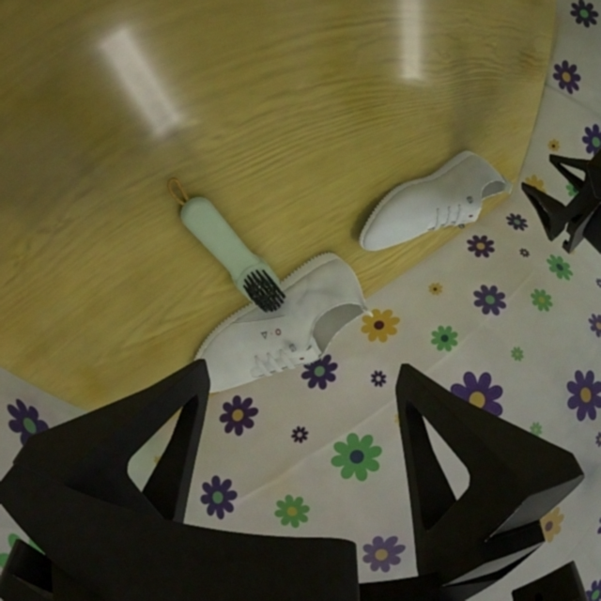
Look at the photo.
Estimate the real-world distance between the white shoe @ 438,197 and the point at 488,508.
Around 0.374 metres.
What distance is the light green shoe brush @ 252,279 from the camera at?
Close to 0.306 metres.
how far is it the light green shoe brush @ 252,279 to the point at 164,490
Close to 0.239 metres.
i need the depth for the point at 164,490
I'd estimate 0.082 metres.
How far off is the white shoe @ 438,197 from whoever took this picture?
Somewhere near 0.347 metres.
